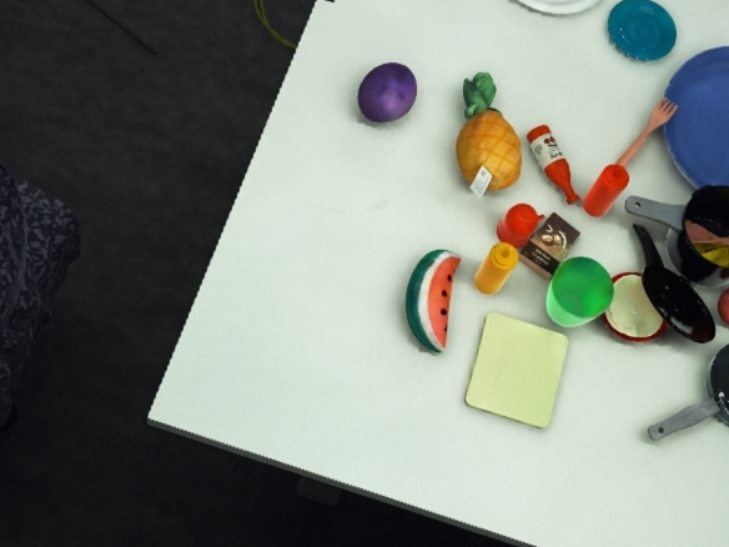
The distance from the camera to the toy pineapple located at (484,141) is 1.8 metres.
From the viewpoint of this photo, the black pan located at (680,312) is 1.8 metres away.
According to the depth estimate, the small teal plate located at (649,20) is 1.9 metres from the camera.
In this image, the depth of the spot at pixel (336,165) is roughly 1.8 metres.
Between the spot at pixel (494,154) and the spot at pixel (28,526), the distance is 1.1 metres.
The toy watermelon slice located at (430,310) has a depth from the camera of 1.7 metres.
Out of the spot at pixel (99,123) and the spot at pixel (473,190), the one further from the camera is the spot at pixel (99,123).
